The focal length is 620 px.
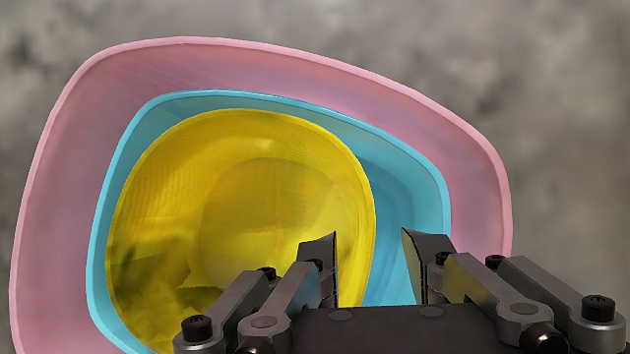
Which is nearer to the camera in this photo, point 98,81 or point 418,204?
point 98,81

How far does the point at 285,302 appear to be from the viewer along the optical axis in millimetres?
134

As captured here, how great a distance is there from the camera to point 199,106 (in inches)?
9.81

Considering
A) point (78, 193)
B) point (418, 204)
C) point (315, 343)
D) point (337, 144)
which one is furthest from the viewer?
point (418, 204)

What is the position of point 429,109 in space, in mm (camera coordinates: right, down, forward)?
(38, -22, 205)

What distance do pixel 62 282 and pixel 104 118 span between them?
68 mm

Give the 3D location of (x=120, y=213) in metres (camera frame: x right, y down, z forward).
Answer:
(-0.075, 0.014, 0.239)

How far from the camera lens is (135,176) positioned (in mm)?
238

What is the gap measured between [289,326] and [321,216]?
0.574ft

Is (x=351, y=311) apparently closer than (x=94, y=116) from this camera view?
Yes

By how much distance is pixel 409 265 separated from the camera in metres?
0.211

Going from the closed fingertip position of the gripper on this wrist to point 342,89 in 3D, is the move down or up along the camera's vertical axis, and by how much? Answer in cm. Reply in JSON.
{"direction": "up", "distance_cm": 5.6}

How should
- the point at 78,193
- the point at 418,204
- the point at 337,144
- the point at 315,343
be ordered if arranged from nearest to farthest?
the point at 315,343 → the point at 337,144 → the point at 78,193 → the point at 418,204

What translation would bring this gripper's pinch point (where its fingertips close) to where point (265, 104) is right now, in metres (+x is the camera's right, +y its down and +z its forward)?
(-0.040, -0.050, 0.003)

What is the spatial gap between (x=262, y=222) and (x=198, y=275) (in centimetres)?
4.0

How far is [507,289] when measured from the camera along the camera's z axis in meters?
0.133

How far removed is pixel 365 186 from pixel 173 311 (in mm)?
103

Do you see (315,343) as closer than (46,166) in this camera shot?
Yes

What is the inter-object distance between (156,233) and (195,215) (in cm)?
3.2

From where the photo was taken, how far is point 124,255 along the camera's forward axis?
0.246 metres

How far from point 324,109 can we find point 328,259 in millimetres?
67

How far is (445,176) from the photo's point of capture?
29.1cm

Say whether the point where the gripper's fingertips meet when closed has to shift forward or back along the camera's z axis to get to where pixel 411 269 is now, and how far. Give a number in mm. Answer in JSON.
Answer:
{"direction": "back", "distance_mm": 33}

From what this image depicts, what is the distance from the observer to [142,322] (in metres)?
0.242

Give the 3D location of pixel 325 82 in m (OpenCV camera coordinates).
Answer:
(0.004, -0.036, 0.235)

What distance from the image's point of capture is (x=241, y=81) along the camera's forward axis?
10.38 inches

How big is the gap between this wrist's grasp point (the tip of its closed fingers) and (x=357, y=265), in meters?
0.016
